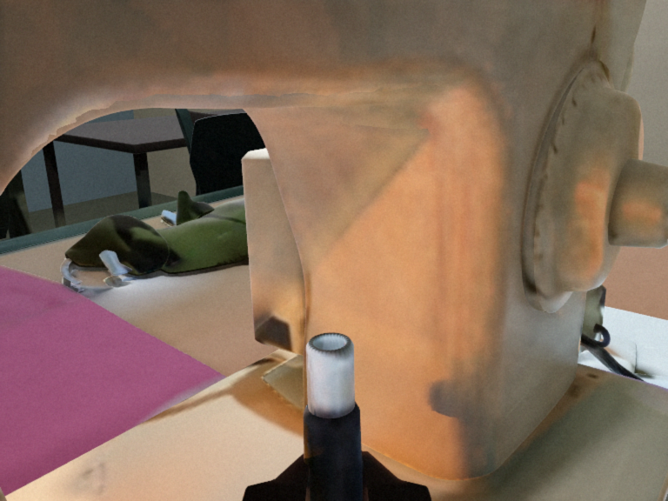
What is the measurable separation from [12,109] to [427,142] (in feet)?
0.346

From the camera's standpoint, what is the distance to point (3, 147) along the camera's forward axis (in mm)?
68

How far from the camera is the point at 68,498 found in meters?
0.197

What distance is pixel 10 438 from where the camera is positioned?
36.4 cm

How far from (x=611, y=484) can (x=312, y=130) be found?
0.521ft

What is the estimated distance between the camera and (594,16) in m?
0.173

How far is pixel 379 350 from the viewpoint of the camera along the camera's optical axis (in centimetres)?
20.4

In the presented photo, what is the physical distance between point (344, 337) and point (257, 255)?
0.394 ft

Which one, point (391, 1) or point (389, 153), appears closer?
point (391, 1)

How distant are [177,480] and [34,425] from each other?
223 millimetres

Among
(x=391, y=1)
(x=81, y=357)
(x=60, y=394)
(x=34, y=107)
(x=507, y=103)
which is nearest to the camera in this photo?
(x=34, y=107)

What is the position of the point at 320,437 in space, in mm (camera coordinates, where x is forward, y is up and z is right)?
(134, -43, -3)

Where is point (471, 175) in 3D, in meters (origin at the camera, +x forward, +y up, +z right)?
(0.157, 0.020, 0.037)

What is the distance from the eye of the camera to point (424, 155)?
0.156m

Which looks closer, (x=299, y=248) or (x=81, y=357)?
(x=299, y=248)

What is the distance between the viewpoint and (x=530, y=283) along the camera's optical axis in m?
0.187

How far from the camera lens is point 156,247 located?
26.20 inches
